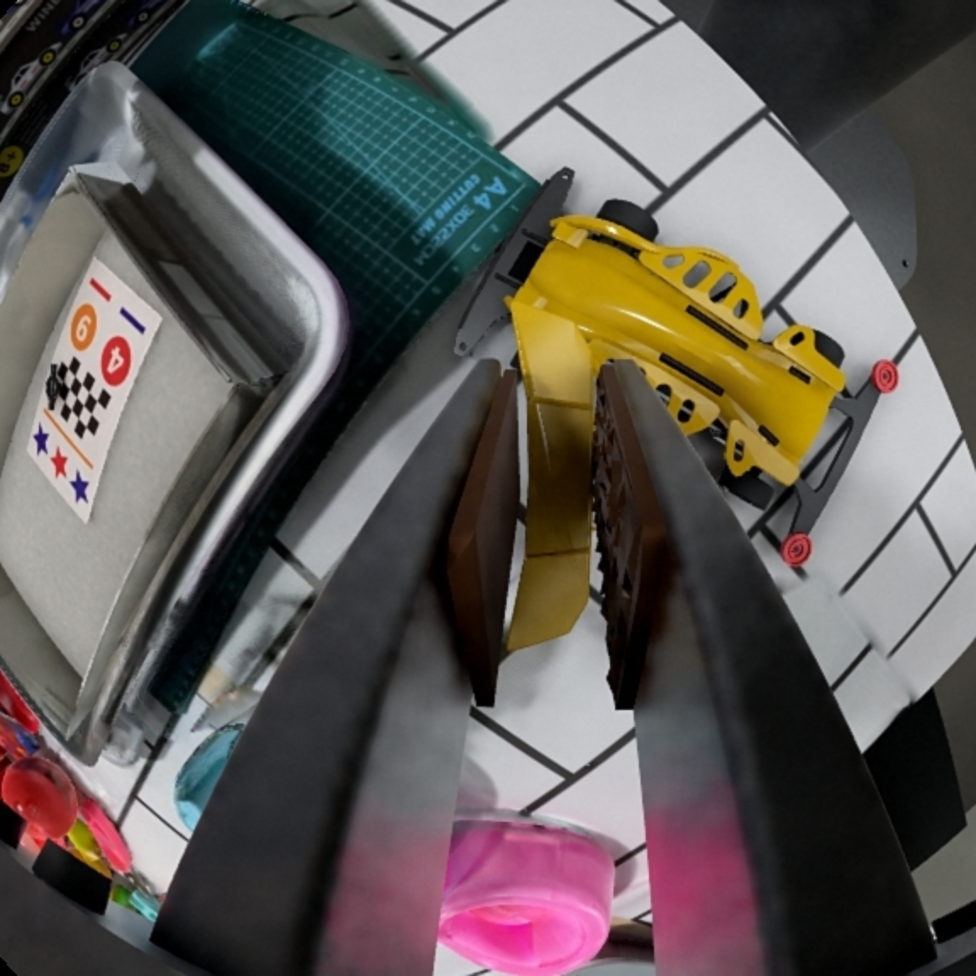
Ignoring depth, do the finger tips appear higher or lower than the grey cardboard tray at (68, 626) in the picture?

In the picture, the finger tips appear higher than the grey cardboard tray at (68, 626).

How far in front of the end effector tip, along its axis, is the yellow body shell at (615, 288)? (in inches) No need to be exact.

About 3in, forward only.

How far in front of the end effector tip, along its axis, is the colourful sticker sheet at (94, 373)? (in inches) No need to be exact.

About 3in, forward only.

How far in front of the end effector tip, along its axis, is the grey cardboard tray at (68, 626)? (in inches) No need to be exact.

About 1in, forward only.

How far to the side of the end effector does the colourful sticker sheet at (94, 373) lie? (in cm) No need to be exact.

That's 20cm left.

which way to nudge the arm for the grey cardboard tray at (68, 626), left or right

The answer is left.

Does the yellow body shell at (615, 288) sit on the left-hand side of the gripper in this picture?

No.

